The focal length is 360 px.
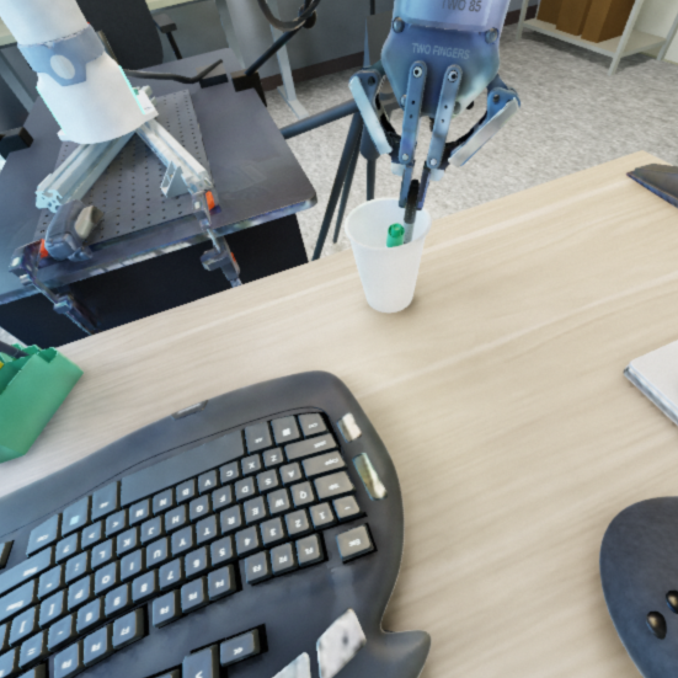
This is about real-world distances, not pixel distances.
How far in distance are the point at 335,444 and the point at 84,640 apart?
21.1 centimetres

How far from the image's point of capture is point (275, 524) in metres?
0.263

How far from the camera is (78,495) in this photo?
1.049 feet

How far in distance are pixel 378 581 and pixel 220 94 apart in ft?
3.705

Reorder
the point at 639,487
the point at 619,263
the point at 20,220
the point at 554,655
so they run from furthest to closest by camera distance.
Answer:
1. the point at 20,220
2. the point at 619,263
3. the point at 639,487
4. the point at 554,655

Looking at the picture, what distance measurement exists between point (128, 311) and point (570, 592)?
0.760m

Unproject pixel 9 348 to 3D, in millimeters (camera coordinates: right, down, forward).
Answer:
(-335, 11, 380)

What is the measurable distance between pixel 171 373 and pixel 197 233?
10.42 inches

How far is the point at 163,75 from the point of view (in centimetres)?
84.2

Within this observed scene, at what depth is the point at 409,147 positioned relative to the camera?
0.298m

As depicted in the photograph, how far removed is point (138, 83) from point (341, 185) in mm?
745

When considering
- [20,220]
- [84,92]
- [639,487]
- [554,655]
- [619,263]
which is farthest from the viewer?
[20,220]

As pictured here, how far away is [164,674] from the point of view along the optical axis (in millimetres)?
217

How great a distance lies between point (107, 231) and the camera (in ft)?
1.985

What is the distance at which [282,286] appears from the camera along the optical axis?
1.629ft

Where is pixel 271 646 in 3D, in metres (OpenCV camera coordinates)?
(-0.043, 0.196, 0.223)

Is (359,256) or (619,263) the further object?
(619,263)

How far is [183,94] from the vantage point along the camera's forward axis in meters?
0.966

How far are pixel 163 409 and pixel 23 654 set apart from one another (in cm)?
21.0

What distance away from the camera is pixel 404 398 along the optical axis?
36.7 centimetres

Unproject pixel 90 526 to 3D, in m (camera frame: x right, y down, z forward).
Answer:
(-0.199, 0.151, 0.291)

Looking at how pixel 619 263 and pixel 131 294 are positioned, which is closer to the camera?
pixel 619 263

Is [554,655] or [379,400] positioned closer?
[554,655]
